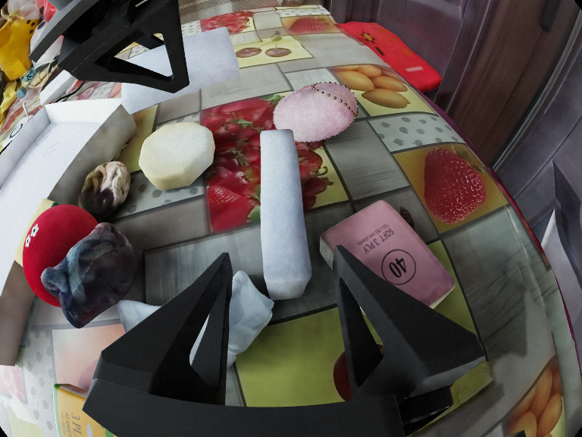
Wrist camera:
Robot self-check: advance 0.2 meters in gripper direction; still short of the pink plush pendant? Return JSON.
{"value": false}
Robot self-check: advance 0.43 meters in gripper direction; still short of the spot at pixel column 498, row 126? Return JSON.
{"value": false}
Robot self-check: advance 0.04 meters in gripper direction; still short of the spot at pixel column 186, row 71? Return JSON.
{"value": true}
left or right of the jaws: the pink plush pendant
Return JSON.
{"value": "right"}
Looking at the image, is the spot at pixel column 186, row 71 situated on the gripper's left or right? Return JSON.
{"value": "left"}
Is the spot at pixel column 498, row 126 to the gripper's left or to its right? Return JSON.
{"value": "right"}
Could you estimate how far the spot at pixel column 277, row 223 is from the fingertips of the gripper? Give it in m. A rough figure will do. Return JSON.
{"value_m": 0.02}
